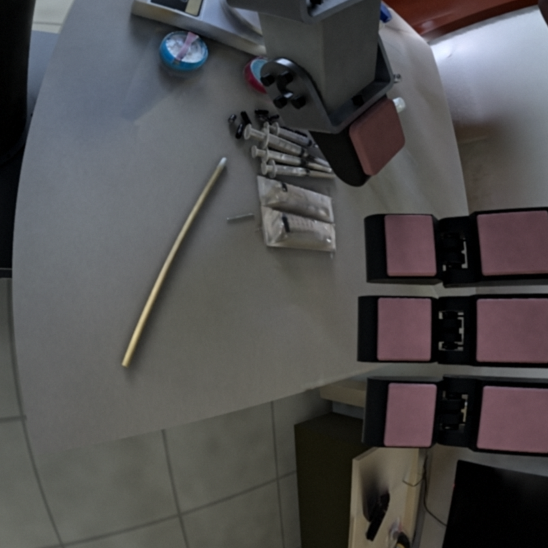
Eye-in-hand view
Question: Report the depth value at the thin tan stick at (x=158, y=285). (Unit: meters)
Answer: 0.275 meters

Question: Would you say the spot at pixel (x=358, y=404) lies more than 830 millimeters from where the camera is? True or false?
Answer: true

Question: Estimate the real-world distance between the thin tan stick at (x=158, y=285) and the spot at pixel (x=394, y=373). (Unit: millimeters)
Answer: 1128 millimeters

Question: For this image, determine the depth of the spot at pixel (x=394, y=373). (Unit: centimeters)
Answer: 118.2 centimeters

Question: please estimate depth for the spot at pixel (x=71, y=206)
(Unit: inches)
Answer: 9.5 inches

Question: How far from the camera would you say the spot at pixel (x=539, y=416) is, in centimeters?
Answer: 8.2 centimeters

